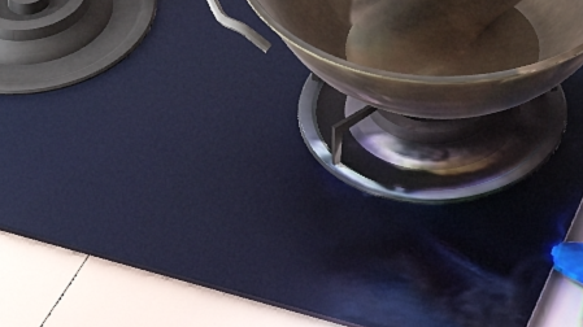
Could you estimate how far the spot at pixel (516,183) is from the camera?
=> 167 centimeters
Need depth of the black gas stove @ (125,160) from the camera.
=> 171 centimeters
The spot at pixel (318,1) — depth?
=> 173 centimeters
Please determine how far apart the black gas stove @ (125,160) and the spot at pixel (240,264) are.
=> 16 centimeters
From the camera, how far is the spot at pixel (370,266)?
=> 161 centimeters
